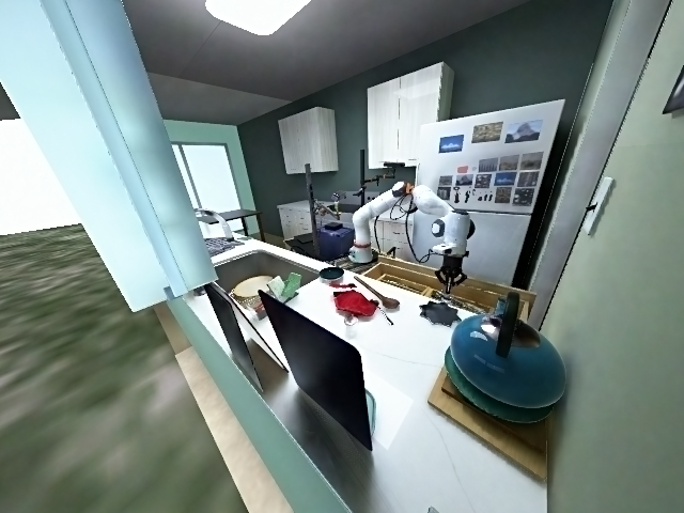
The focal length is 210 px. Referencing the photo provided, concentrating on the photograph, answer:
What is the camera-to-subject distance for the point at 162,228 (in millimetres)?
311

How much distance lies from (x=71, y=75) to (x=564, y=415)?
0.846 meters

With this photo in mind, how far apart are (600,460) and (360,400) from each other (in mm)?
283

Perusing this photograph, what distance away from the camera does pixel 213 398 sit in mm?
1454

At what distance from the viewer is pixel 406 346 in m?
0.627

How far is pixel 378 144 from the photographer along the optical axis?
2251mm

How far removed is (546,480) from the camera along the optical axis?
0.352 m

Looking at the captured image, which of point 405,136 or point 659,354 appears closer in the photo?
point 659,354

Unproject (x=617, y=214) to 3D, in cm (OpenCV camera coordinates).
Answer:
(50.8, -7.8, 38.1)

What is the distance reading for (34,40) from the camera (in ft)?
0.678

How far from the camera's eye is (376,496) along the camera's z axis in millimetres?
348

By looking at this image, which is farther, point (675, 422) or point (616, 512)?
point (616, 512)

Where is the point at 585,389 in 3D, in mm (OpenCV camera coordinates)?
(375, 205, 318)

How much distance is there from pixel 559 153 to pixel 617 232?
196.0cm

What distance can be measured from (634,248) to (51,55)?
0.750 m

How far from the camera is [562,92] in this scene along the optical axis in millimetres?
1537

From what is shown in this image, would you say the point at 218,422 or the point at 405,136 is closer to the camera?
the point at 218,422
